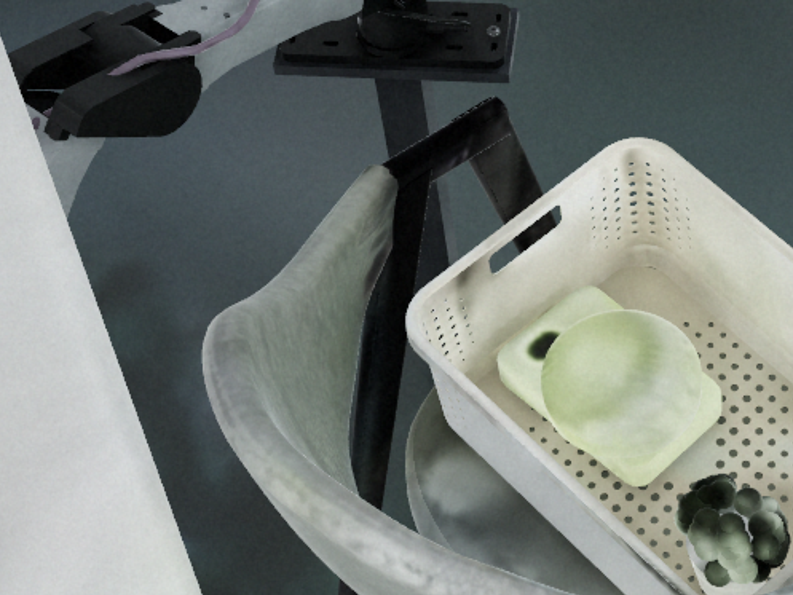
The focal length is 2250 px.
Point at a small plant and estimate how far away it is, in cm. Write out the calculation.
Pixel: (737, 546)
Opposite edges: (688, 553), (784, 514)
Size in pixels = sqrt((784 - 688)**2 + (553 - 514)**2) = 104 px
Actual size ~ 7.7 cm
Depth = focal length * actual size / size in pixels = 2250 * 7.7 / 104 = 166.6 cm
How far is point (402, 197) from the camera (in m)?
1.723
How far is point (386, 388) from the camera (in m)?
1.871
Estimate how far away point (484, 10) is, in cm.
200.7
